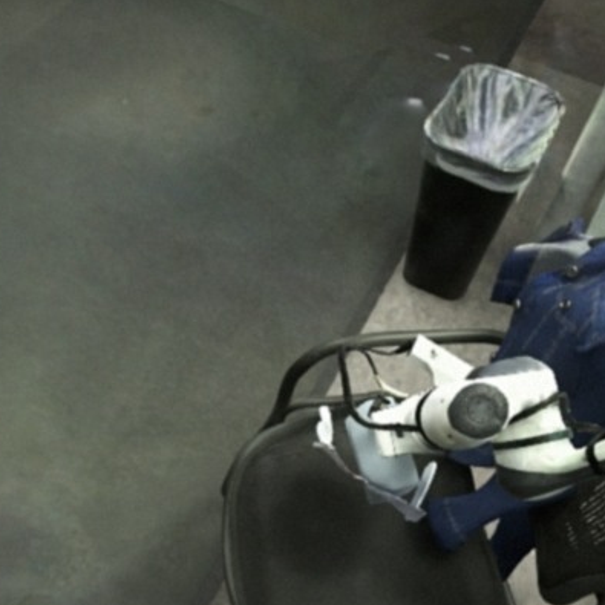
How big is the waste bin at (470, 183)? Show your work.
Real size ~ 60.1 cm
Edges: (408, 283), (519, 75)
Apparent size = sqrt((519 - 408)**2 + (283 - 75)**2) = 236 px
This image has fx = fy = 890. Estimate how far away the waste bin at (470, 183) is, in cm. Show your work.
Depth = focal length * real size / apparent size = 890 * 60.1 / 236 = 226.6 cm
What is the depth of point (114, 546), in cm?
199.7
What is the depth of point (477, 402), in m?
1.063
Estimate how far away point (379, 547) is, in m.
1.560
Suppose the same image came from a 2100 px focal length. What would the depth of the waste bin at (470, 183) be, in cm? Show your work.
Depth = focal length * real size / apparent size = 2100 * 60.1 / 236 = 534.8 cm
